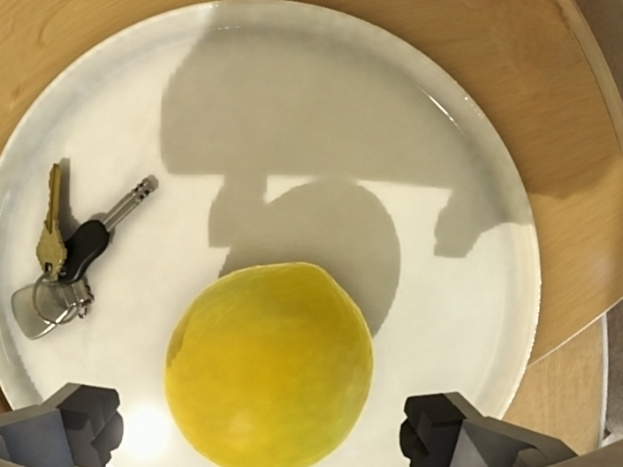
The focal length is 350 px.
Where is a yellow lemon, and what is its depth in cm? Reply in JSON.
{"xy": [308, 350], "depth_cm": 9.0}
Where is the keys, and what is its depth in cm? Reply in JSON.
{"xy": [50, 308], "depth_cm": 14.5}
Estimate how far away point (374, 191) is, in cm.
13.6
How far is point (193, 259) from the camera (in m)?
0.14
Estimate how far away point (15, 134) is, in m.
0.12
